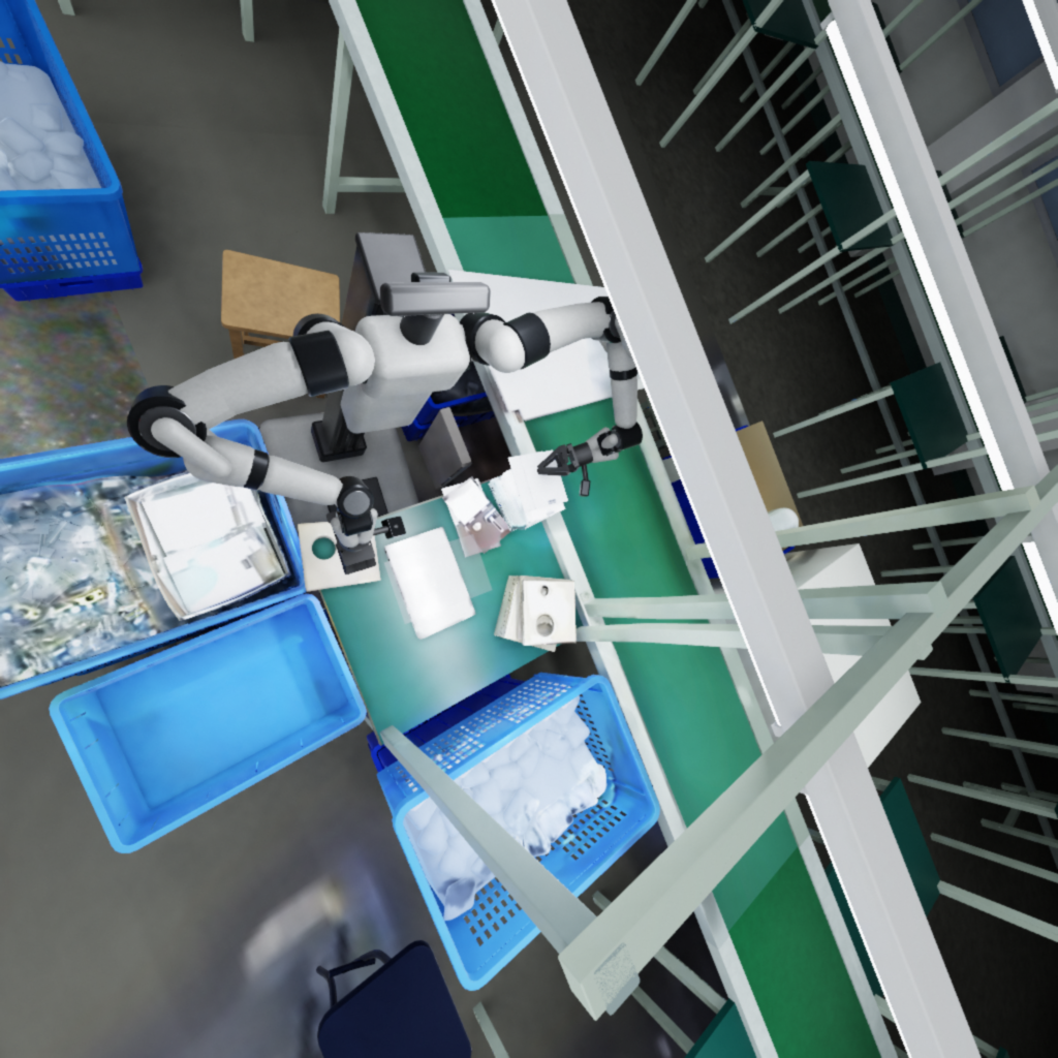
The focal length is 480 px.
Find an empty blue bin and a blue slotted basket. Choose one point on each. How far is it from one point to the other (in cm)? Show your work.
Empty blue bin: pixel (248, 670), depth ~ 116.5 cm
Blue slotted basket: pixel (633, 780), depth ~ 140.2 cm
Gap in the image plane ~ 107.3 cm
Depth gap = 140.2 - 116.5 = 23.7 cm
Total distance = sqrt(gap in the image plane**2 + depth gap**2) = sqrt(107.3**2 + 23.7**2) = 109.9 cm
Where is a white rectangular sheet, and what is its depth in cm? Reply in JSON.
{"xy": [543, 486], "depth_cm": 132.4}
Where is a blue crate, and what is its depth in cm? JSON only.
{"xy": [113, 222], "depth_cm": 141.6}
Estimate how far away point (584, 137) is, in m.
0.569
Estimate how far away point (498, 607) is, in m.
1.346
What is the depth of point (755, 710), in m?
1.706
